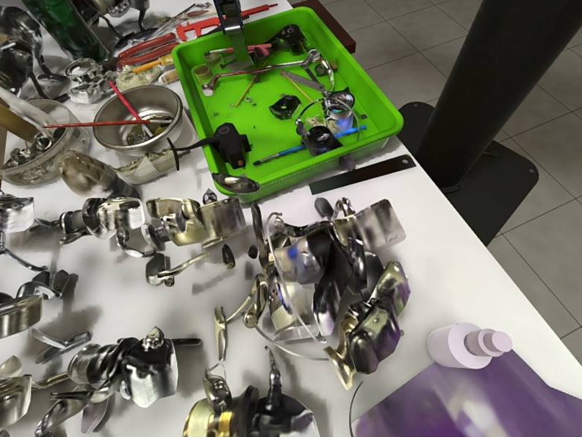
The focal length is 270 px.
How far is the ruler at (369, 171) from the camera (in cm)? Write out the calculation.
Real size ≈ 16.5 cm
Endpoints: (310, 189), (412, 159)
Size in the image = √((412 − 310)² + (189 − 159)²) = 106 px
Distance from the camera = focal length × real size ÷ size in the image = 270 × 16.5 ÷ 106 = 42.0 cm
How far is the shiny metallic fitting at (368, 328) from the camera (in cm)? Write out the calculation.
Real size ≈ 11.1 cm
Endpoints: (344, 386), (398, 261)
Size in the image = √((398 − 344)² + (386 − 261)²) = 136 px
Distance from the camera = focal length × real size ÷ size in the image = 270 × 11.1 ÷ 136 = 22.0 cm
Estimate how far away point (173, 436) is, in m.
0.275
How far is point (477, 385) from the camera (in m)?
0.279
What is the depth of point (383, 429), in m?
0.267
